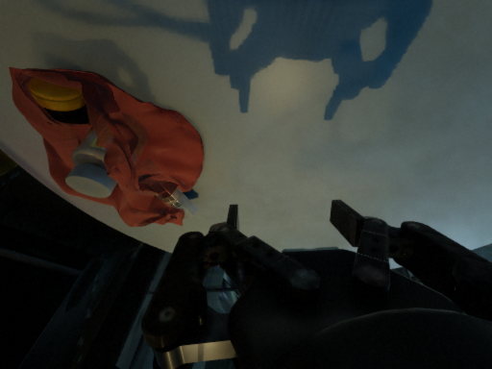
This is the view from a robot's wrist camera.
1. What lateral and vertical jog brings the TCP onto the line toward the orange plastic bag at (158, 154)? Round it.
left by 5 inches, up by 2 inches
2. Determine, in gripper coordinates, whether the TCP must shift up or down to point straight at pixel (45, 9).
up
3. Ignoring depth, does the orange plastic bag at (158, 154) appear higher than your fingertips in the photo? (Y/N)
Y
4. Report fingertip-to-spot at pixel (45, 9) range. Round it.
11 inches
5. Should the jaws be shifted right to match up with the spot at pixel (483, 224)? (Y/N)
Y
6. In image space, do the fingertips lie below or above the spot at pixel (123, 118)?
below
